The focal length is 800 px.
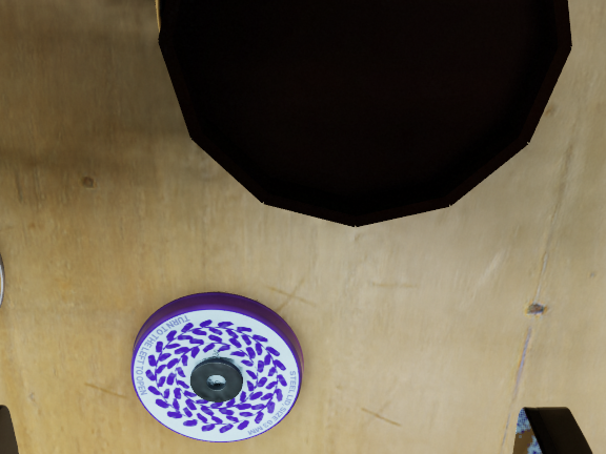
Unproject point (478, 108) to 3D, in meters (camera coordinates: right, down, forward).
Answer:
(0.028, -0.019, 0.130)

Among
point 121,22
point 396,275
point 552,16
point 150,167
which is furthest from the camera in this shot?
point 396,275

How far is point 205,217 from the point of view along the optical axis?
11.08 inches

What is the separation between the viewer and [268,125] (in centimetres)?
13.1

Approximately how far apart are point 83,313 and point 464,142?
20.6cm

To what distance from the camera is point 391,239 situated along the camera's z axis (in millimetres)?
286

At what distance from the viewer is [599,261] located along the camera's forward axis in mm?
290

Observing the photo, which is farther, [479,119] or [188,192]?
[188,192]

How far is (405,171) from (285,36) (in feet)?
0.100

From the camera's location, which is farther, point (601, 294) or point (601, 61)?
point (601, 294)

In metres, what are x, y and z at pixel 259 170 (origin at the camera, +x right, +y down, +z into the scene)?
(-0.007, -0.009, 0.132)

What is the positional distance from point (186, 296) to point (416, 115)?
7.15 inches

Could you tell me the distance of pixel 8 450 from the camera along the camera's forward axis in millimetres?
117

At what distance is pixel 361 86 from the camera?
12.8 cm

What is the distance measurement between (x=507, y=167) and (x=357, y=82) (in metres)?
0.157

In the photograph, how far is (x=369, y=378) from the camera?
31.5 cm

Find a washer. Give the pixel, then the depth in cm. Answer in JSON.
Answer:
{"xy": [199, 389], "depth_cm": 30.2}

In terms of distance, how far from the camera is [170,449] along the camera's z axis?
332 millimetres
